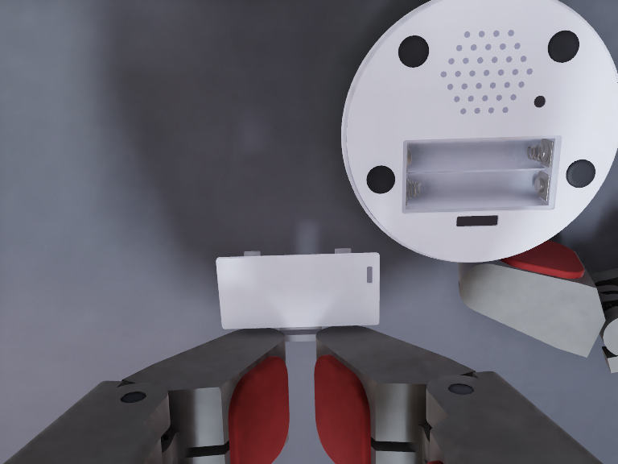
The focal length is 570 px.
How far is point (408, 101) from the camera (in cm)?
17.8
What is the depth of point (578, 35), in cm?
17.2
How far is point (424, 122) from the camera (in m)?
0.180
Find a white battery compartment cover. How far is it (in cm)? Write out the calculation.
Location: (294, 289)
Endpoints: (219, 298), (379, 293)
Size in the image = √((379 - 219)² + (298 - 293)²) = 160 px
Physical size ≈ 5.0 cm
Depth = focal length × physical size / size in the image = 570 × 5.0 / 160 = 17.8 cm
